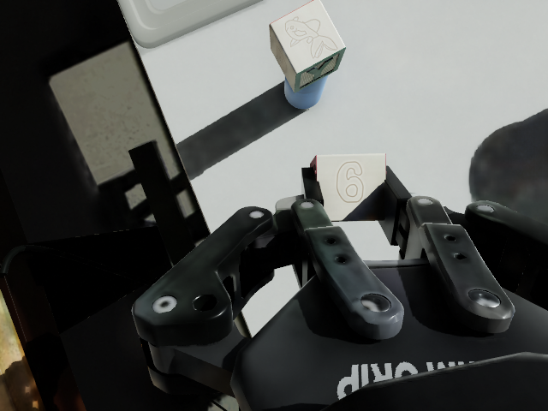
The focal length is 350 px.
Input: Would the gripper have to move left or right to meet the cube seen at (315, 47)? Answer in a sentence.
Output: For alignment with the cube seen at (315, 47), the direction of travel is left.
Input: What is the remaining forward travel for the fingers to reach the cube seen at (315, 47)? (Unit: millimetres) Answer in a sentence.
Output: Along where the gripper points, the separation between its tips and the cube seen at (315, 47) is 42 millimeters.
